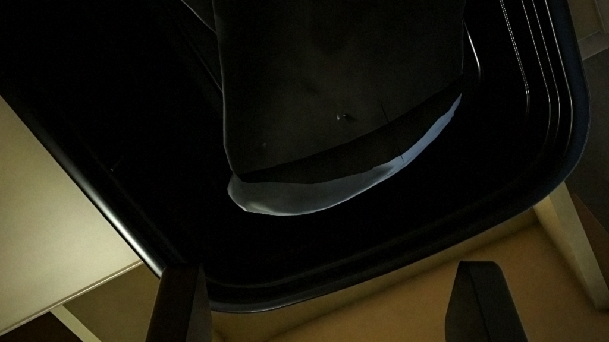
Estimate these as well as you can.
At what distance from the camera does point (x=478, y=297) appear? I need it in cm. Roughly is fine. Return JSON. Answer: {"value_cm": 9}
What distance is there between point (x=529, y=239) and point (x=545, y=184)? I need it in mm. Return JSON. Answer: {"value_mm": 312}
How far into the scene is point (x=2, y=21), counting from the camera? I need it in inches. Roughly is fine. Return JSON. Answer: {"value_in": 6}
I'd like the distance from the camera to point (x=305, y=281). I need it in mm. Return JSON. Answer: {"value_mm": 196}
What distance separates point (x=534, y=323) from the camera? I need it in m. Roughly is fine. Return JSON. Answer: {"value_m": 0.39}
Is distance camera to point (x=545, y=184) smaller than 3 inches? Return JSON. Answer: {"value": false}
